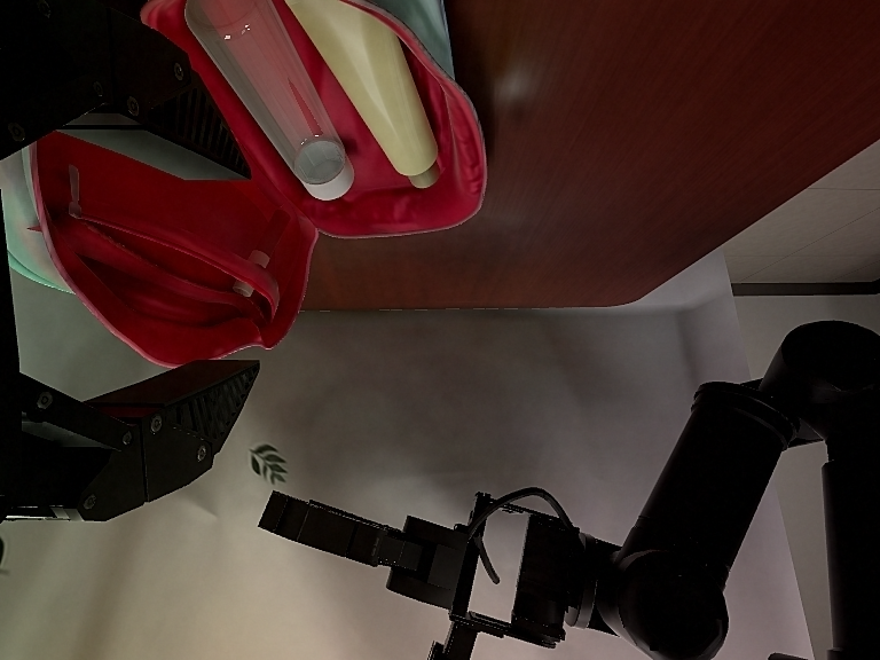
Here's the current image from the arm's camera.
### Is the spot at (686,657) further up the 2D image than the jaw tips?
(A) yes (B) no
(B) no

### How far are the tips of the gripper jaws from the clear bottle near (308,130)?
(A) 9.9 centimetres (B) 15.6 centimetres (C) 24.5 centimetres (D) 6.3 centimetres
(A) 9.9 centimetres

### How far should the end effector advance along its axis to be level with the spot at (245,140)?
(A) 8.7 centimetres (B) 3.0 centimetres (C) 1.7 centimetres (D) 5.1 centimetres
(A) 8.7 centimetres

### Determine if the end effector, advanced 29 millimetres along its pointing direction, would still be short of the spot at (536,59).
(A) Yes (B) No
(A) Yes

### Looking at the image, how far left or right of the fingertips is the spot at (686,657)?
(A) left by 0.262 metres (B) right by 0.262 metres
(B) right by 0.262 metres

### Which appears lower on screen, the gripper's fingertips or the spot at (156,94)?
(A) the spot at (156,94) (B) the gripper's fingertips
(B) the gripper's fingertips

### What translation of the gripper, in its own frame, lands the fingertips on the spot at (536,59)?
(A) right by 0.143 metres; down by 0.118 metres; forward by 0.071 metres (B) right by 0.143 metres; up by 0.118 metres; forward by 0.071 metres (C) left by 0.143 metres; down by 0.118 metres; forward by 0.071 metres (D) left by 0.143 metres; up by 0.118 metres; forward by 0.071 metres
(B) right by 0.143 metres; up by 0.118 metres; forward by 0.071 metres

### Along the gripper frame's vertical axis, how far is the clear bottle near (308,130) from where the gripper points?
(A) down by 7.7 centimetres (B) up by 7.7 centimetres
(B) up by 7.7 centimetres

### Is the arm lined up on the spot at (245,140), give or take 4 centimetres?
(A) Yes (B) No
(B) No

